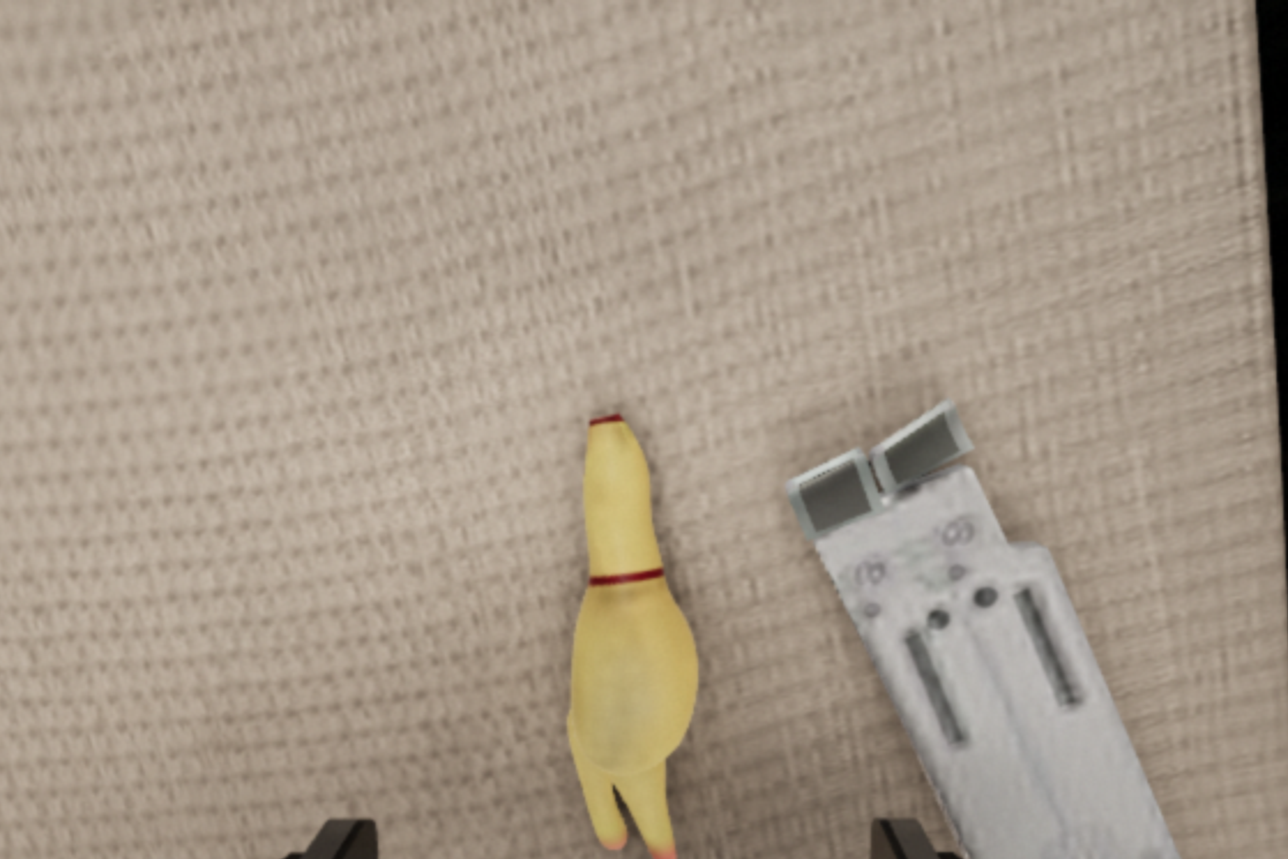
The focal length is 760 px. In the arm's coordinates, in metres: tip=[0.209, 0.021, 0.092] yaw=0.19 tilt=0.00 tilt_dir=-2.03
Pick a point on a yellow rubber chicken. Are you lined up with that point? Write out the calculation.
Yellow rubber chicken: pixel (625, 583)
Where the gripper would land: (639, 651)
Offset right in the image ≈ -0.004 m
Offset up in the image ≈ 0.018 m
Image right, in the arm's axes = (cos(yaw), sin(yaw)) = (cos(0.19), sin(0.19)) = (0.982, 0.189)
Image up, in the arm's axes = (-sin(yaw), cos(yaw)) = (-0.189, 0.982)
Move = offset right · image right + offset up · image up = -0.004 · (0.982, 0.189) + 0.018 · (-0.189, 0.982) = (-0.007, 0.017) m
Goal = tip + move = (0.209, 0.021) + (-0.007, 0.017) = (0.202, 0.038) m
Distance to move = √((-0.007)² + 0.017²) = 0.018 m
Lined up (within 0.02 m)? 0.018 < 0.02, so yes
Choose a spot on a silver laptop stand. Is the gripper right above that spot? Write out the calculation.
Silver laptop stand: pixel (1042, 719)
Where the gripper would land: (639, 651)
Offset right in the image ≈ 0.128 m
Offset up in the image ≈ -0.029 m
Image right, in the arm's axes = (cos(yaw), sin(yaw)) = (cos(0.19), sin(0.19)) = (0.982, 0.189)
Image up, in the arm's axes = (-sin(yaw), cos(yaw)) = (-0.189, 0.982)
Move = offset right · image right + offset up · image up = 0.128 · (0.982, 0.189) + (-0.029) · (-0.189, 0.982) = (0.131, -0.004) m
Goal = tip + move = (0.209, 0.021) + (0.131, -0.004) = (0.340, 0.017) m
Distance to move = √(0.131² + (-0.004)²) = 0.131 m
Lined up (within 0.02 m)? 0.131 ≥ 0.02, so no
